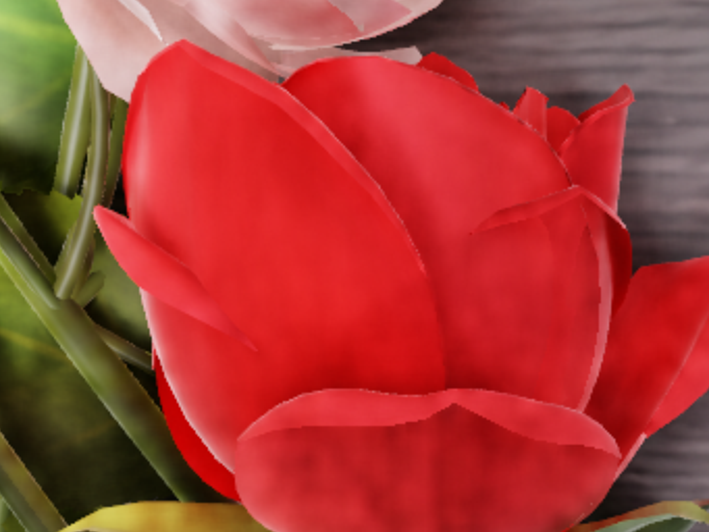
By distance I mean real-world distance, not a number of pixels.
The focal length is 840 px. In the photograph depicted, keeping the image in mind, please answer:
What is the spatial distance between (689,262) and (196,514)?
6.9 centimetres

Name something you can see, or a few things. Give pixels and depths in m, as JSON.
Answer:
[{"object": "red flower", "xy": [300, 316], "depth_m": 0.070}]

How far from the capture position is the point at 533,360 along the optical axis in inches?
3.14

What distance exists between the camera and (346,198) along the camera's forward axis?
0.07 m

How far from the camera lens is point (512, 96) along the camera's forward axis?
11.5cm

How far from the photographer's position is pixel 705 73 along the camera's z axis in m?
0.11

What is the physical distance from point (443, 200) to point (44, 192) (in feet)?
0.22

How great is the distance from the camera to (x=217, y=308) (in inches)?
2.80

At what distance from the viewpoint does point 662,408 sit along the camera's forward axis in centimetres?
8.3

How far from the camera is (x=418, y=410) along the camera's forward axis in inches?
2.29

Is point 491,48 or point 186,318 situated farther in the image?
point 491,48

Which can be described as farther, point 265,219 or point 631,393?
point 631,393

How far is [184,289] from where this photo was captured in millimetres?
71

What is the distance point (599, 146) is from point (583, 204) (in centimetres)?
1.2

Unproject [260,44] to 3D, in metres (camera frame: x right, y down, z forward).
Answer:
(-0.011, -0.026, 0.100)

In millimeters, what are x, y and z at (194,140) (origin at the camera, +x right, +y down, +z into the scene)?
(-13, -10, 69)

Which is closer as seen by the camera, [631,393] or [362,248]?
[362,248]

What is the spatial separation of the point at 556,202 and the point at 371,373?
23 mm
